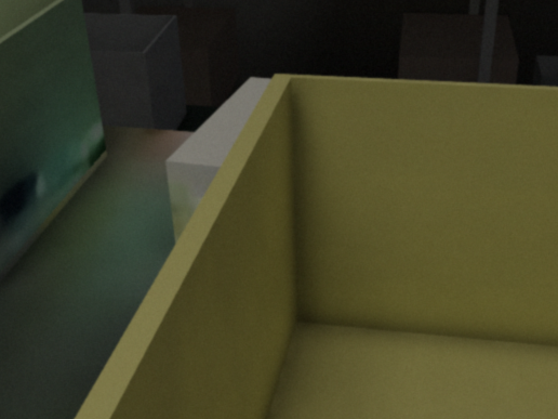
[request] Please compare pixel (174, 199) and pixel (534, 244) and say which is nearer to the camera.
[reply] pixel (534, 244)
[request] Please compare pixel (195, 230) and pixel (479, 173) and say which is nearer to the camera.
[reply] pixel (195, 230)
[request] Please compare pixel (207, 349) and pixel (290, 393) and say which is nearer to the camera.
[reply] pixel (207, 349)
